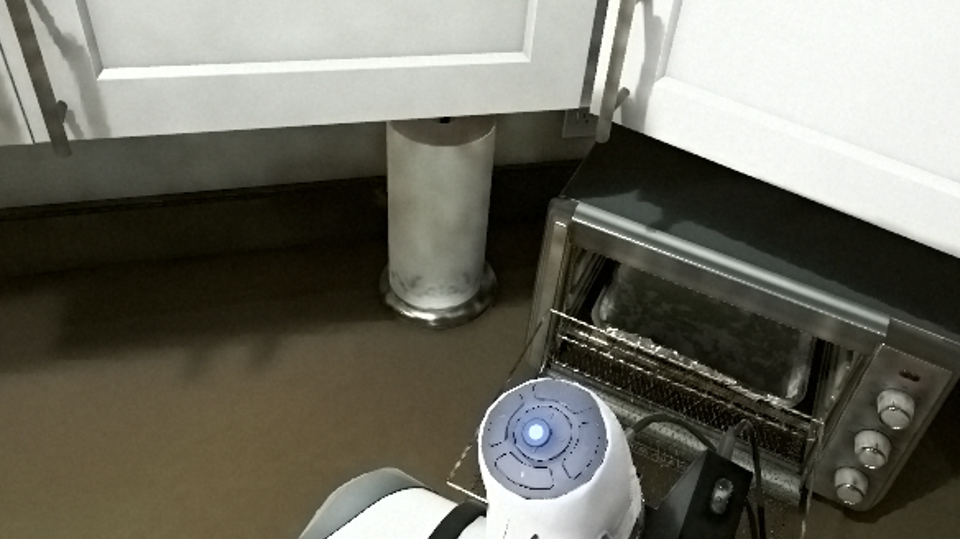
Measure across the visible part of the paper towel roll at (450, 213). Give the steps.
True span ≈ 12.7 cm
Edges: (387, 213), (488, 213)
Apparent span = 488 - 387 = 101 px
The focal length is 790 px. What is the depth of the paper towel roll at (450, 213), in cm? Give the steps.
Distance = focal length · true span / apparent span = 790 · 12.7 / 101 = 99.3 cm
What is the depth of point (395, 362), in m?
1.033
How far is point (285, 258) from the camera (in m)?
1.152
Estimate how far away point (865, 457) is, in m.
0.840
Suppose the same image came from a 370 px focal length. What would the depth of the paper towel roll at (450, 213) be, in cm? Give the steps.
Distance = focal length · true span / apparent span = 370 · 12.7 / 101 = 46.5 cm
